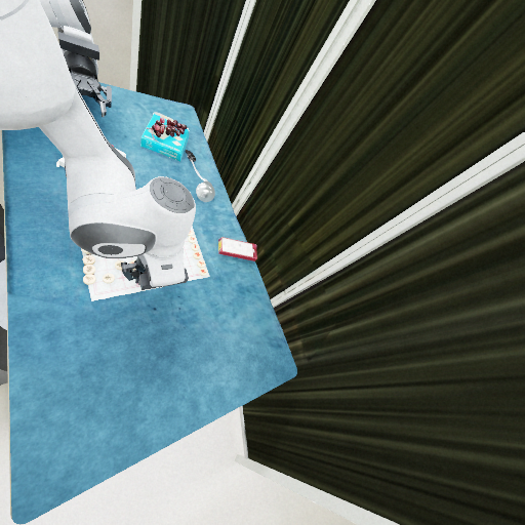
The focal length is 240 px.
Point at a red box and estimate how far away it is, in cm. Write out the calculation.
Pixel: (232, 245)
Opposite edges: (218, 245), (256, 252)
Size in the image = √((256 - 218)² + (252 - 245)²) = 39 px
Real size ≈ 13.6 cm
Depth = focal length · real size / size in the image = 240 · 13.6 / 39 = 83.7 cm
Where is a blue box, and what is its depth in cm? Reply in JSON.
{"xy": [174, 149], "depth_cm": 85.8}
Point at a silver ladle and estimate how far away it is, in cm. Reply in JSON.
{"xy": [204, 195], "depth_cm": 83.6}
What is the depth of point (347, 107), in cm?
56.3
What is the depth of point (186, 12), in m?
0.974
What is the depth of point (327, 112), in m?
0.600
